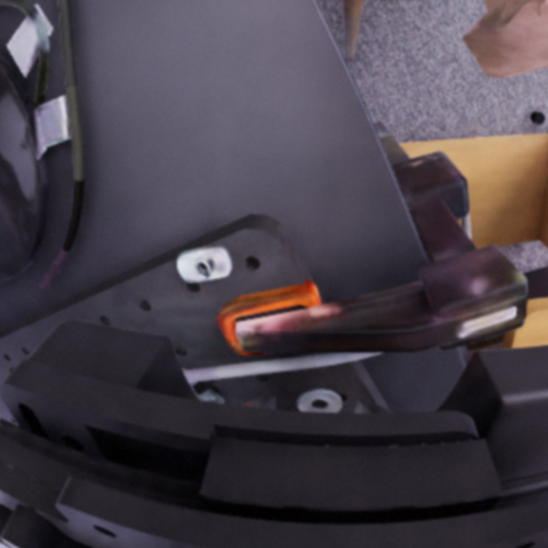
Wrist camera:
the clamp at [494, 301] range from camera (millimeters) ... 94
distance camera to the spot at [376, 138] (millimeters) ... 113
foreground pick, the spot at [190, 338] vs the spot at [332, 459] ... spot at [332, 459]
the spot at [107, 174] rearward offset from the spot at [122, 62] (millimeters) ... 23
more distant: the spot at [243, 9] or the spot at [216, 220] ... spot at [216, 220]
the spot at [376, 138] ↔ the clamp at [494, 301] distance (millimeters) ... 63
